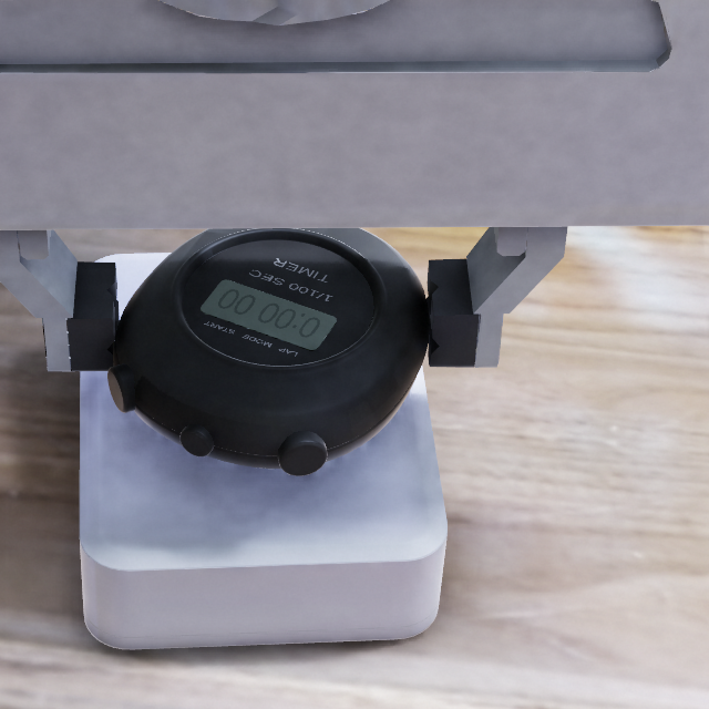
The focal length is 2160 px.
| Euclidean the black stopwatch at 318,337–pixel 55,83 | 3.3 in |
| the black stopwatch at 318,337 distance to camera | 17.5 in |
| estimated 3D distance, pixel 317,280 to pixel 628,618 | 4.0 in |
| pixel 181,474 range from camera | 18.1 in |
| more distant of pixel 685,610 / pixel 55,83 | pixel 685,610 |
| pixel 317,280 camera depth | 18.0 in |
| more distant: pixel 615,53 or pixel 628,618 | pixel 628,618 |
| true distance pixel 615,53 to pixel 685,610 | 5.5 in |
